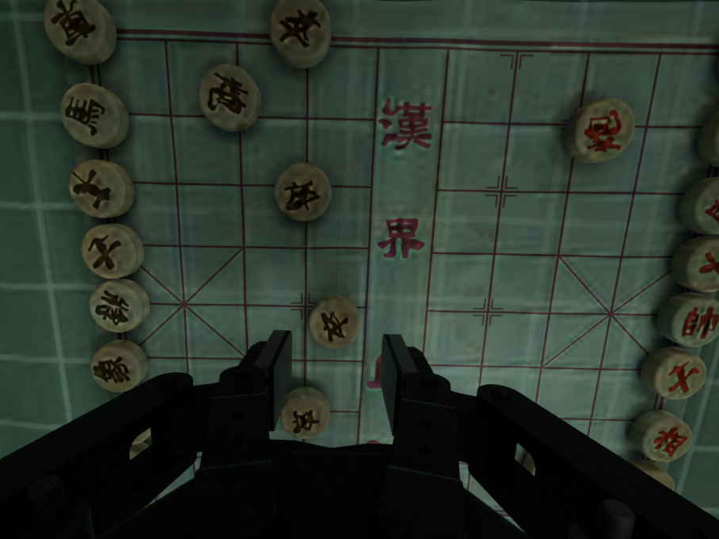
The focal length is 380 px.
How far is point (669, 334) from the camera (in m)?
0.183
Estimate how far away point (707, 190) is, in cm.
16.5
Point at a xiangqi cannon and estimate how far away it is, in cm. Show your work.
Position in the image: (229, 109)
Edges: (208, 119), (251, 76)
Span in pixels = sqrt((251 - 208)^2 + (119 - 76)^2) = 61 px
Actual span: about 2.5 cm
Depth = focal length * actual span / span in pixels = 380 * 2.5 / 61 = 15.6 cm
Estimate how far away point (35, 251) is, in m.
0.186
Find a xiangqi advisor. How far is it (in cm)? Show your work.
Position in the image: (116, 250)
Edges: (112, 223), (112, 278)
Span in pixels = 278 - 223 = 55 px
Actual span: about 2.5 cm
Depth = focal length * actual span / span in pixels = 380 * 2.5 / 55 = 17.3 cm
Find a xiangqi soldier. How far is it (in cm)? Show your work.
Position in the image: (296, 23)
Edges: (269, 34), (331, 34)
Span in pixels = 331 - 269 = 62 px
Actual span: about 2.5 cm
Depth = focal length * actual span / span in pixels = 380 * 2.5 / 62 = 15.3 cm
